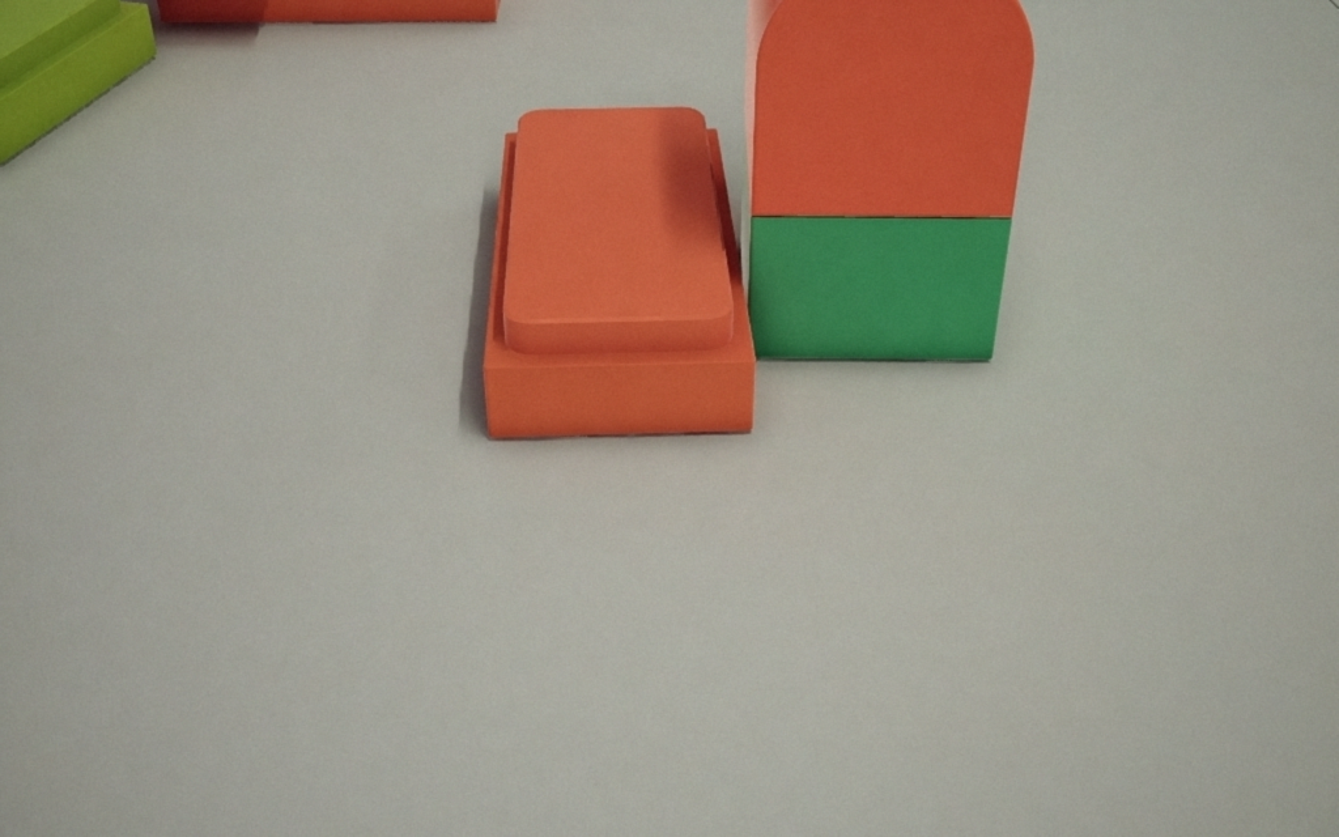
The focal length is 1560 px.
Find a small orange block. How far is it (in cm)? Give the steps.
Location: (589, 334)
Endpoints: (491, 273), (739, 268)
Span in the image = √((739 - 491)² + (273 - 268)²) = 248 px
Physical span ≈ 3.1 cm
Distance = focal length · physical span / span in the image = 1560 · 3.1 / 248 = 19.5 cm
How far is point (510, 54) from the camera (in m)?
0.279
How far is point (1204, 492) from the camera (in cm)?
17.5
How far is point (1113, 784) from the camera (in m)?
0.141
